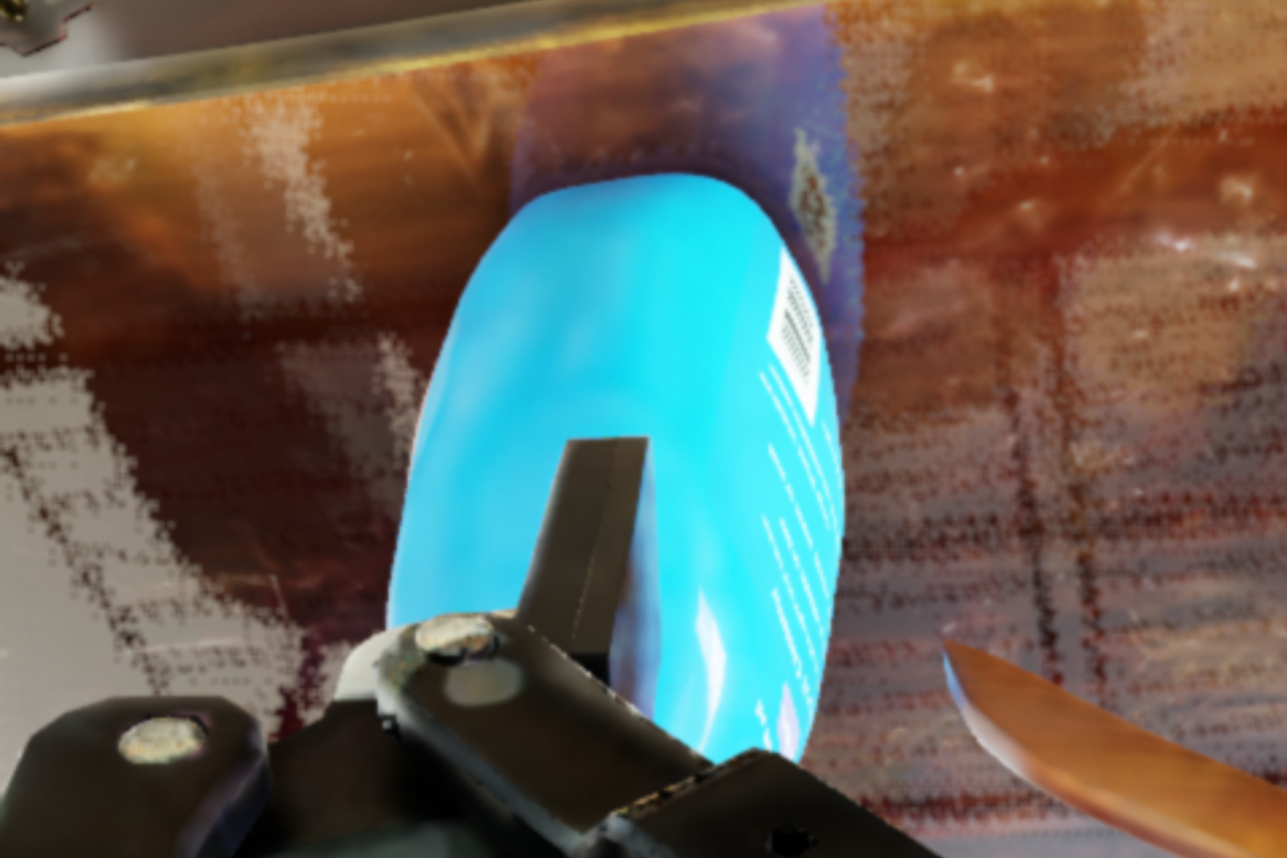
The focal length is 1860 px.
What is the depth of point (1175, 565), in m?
0.510
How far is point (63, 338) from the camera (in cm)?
47.3
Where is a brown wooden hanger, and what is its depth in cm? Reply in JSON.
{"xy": [1264, 821], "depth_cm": 38.0}
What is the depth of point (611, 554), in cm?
13.6
